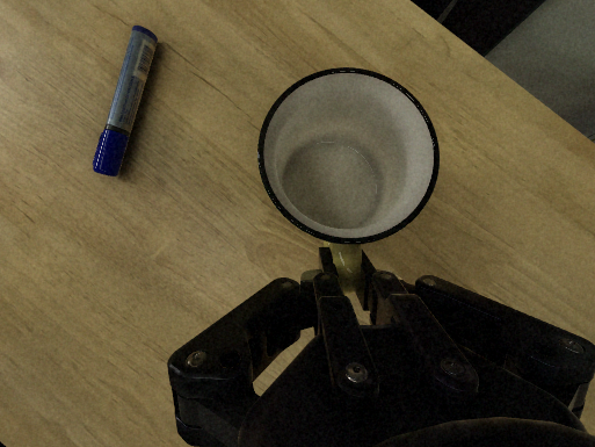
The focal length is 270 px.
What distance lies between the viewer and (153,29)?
0.233 meters

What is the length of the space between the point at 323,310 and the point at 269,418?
3.6cm

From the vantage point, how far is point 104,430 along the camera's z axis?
23.7cm

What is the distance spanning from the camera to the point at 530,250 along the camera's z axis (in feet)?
0.735

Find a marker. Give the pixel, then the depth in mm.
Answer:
(120,119), 217 mm

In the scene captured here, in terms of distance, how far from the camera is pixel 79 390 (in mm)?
237

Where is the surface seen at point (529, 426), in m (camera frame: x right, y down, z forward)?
(0.032, 0.027, 0.036)

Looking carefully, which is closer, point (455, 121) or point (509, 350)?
point (509, 350)

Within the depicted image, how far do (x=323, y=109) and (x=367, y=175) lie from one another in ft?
0.233

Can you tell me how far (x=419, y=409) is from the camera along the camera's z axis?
2.61 inches

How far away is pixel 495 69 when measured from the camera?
223 millimetres

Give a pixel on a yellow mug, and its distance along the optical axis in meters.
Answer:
(361, 181), 0.212 meters

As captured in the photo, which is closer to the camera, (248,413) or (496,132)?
(248,413)

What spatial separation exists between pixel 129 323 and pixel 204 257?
8.3 centimetres

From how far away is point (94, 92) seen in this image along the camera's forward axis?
235 mm

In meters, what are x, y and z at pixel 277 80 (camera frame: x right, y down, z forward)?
(-0.016, -0.129, 0.230)

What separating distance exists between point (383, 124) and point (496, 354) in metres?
0.133

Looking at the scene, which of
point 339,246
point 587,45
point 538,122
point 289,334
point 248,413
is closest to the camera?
point 248,413

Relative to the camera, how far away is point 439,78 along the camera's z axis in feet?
0.739
